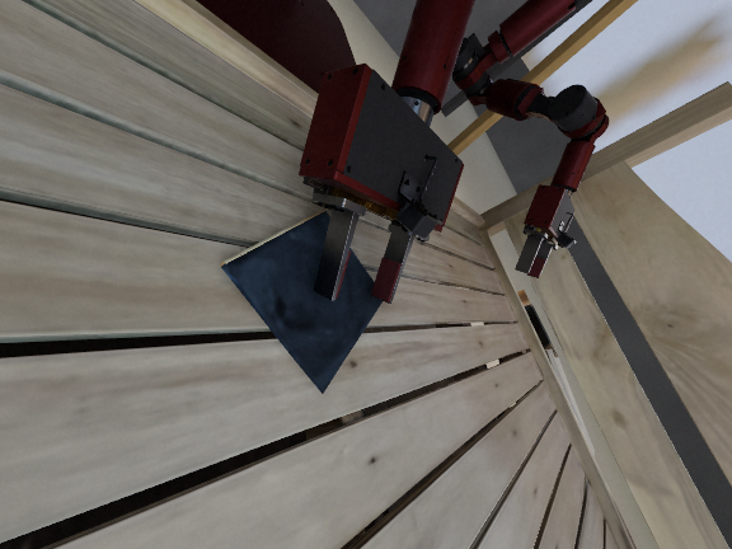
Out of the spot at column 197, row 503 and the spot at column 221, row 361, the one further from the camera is the spot at column 221, row 361.
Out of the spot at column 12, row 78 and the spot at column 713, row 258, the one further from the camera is the spot at column 713, row 258.
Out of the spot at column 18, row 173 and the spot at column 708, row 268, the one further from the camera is the spot at column 708, row 268.
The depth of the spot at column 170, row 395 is 5.7 inches.
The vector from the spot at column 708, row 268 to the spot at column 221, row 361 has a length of 32.5 inches.
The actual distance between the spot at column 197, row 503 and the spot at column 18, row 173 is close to 7.1 inches.
